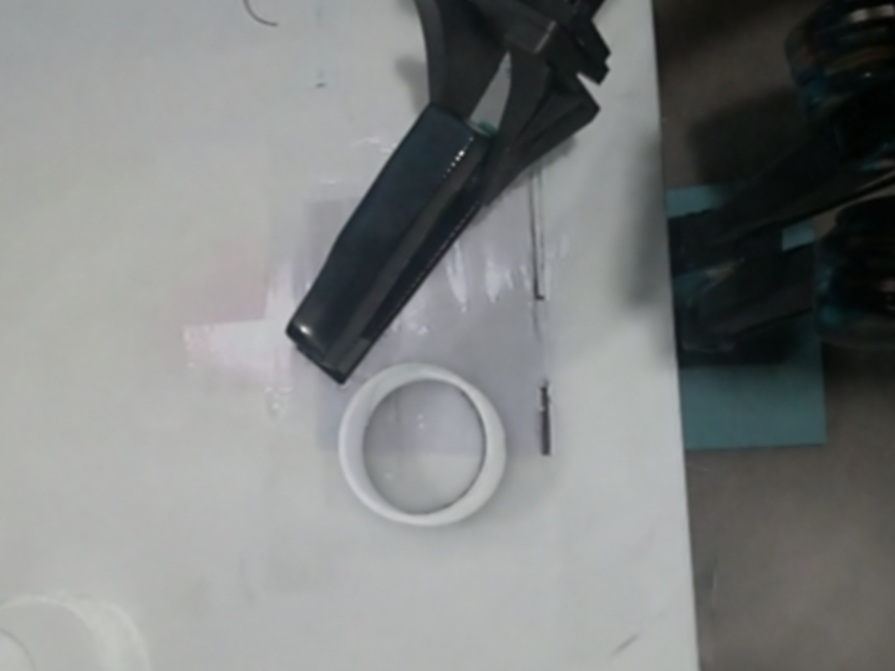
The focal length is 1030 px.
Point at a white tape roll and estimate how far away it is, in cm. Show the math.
Position in the image: (351, 466)
Endpoints: (339, 443), (505, 443)
Size in pixels = 505 - 339 = 166 px
Real size ≈ 10.0 cm
Distance = focal length × real size / size in pixels = 1030 × 10.0 / 166 = 62.0 cm
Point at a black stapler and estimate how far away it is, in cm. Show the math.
Position in the image: (406, 192)
Endpoints: (309, 359), (480, 119)
Size in pixels = √((480 - 309)² + (359 - 119)²) = 295 px
Real size ≈ 15.7 cm
Distance = focal length × real size / size in pixels = 1030 × 15.7 / 295 = 54.8 cm
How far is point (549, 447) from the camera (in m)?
0.62
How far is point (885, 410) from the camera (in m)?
1.24
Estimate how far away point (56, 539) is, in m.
0.72
